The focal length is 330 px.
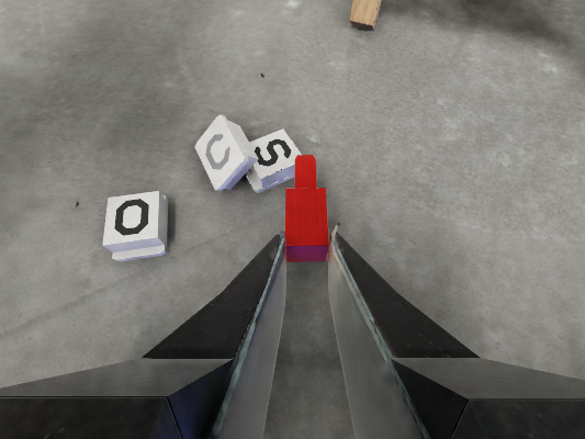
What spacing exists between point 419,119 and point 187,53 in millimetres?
147

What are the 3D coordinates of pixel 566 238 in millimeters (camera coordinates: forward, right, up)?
(146, 125, -9)

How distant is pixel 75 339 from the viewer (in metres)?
0.129

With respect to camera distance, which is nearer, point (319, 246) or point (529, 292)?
point (319, 246)

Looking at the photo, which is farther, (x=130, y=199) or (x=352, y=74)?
(x=352, y=74)

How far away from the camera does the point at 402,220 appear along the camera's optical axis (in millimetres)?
151

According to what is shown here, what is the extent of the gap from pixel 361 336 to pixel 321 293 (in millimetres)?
70

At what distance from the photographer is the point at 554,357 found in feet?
0.403

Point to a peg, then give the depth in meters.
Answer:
[299, 227], 0.105 meters

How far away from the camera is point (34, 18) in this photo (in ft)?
0.735

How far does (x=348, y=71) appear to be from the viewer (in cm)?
19.8

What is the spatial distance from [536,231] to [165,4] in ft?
0.874

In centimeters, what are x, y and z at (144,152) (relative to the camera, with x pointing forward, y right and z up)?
(17.1, -7.6, 3.5)

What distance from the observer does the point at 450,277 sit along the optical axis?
0.453ft

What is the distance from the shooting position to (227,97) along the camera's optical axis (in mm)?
189

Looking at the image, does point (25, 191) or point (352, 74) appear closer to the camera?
point (25, 191)

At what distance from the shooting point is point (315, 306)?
0.133 metres

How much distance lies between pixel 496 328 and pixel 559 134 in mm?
119
